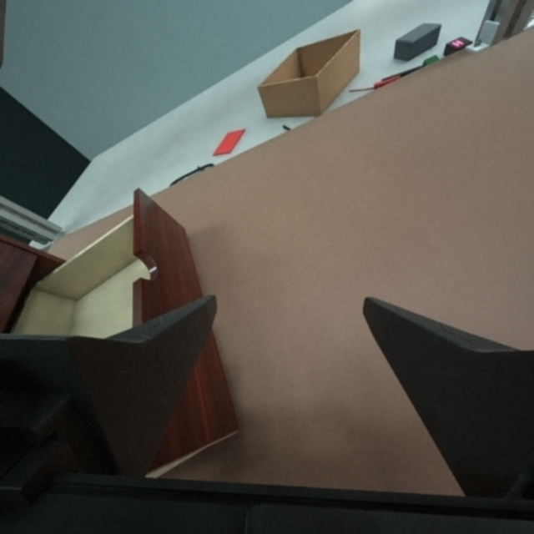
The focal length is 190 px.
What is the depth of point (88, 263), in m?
0.322
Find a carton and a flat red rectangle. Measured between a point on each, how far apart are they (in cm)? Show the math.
Carton: at (326, 77), depth ~ 38.6 cm
Flat red rectangle: at (225, 142), depth ~ 53.4 cm
Gap in the image plane ~ 24.1 cm
Depth gap = 53.4 - 38.6 = 14.8 cm
Straight-line distance = sqrt(gap in the image plane**2 + depth gap**2) = sqrt(24.1**2 + 14.8**2) = 28.3 cm
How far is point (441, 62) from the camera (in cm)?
33.6
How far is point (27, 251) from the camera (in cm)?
28.3
